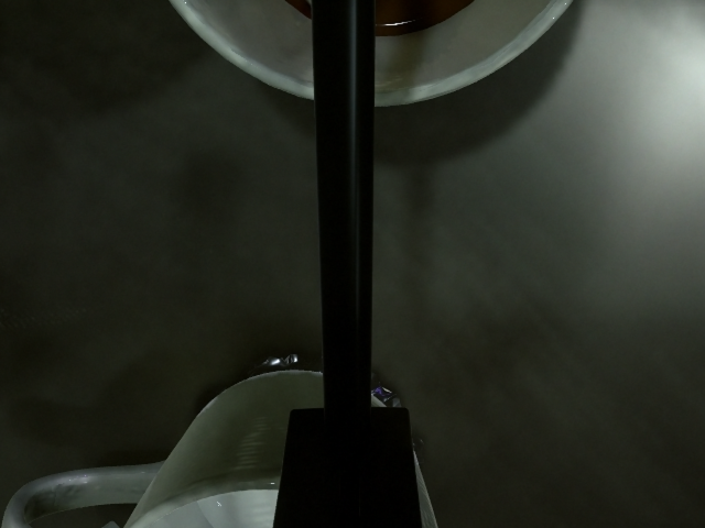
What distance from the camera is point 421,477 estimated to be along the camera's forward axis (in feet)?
0.747

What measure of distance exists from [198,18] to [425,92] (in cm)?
4.4

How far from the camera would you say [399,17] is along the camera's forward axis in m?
0.201

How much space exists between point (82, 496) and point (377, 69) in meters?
0.142

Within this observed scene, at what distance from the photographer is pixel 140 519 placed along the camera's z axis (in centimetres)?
18.7

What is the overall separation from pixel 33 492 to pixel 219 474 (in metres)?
0.059

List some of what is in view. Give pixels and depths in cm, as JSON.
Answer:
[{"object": "black utensil", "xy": [354, 245], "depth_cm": 10.3}]

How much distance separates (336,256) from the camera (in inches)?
4.08

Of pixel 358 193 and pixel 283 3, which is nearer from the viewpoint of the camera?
pixel 358 193

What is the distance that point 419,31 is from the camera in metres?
0.200

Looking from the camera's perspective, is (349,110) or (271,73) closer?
(349,110)

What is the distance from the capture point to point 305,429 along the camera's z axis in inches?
4.59

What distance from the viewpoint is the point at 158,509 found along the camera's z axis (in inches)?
7.30

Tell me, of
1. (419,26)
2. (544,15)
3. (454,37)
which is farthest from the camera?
(419,26)

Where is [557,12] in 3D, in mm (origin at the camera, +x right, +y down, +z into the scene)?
(37, -45, 146)

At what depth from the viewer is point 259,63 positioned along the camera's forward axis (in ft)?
0.503

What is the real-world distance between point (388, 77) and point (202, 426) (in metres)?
0.112

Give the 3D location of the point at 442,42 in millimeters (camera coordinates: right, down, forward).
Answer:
(20, -49, 182)
